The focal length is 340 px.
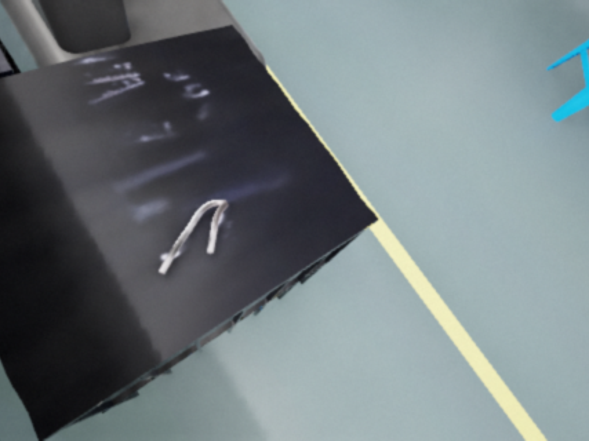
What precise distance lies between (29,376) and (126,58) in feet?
1.413

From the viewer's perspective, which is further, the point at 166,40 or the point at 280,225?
the point at 166,40

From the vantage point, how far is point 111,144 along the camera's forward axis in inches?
18.51

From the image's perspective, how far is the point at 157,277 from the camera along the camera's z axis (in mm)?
422

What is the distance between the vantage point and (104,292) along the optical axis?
401 millimetres

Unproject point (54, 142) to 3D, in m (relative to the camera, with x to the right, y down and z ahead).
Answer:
(-0.304, -0.099, 0.453)

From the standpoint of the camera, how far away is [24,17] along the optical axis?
729 mm

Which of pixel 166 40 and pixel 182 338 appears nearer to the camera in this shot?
pixel 182 338

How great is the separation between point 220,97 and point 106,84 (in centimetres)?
15.5

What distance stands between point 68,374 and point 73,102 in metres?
0.342

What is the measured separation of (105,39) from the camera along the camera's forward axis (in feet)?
2.367

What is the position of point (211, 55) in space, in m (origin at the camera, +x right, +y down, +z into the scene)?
(-0.135, -0.268, 0.566)

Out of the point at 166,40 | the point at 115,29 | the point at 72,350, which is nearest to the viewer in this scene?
the point at 72,350

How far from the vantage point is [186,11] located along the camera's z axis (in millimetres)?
827

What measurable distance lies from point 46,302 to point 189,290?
146 millimetres

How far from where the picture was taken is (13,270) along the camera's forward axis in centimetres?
39.1

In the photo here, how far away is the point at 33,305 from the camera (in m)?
0.383
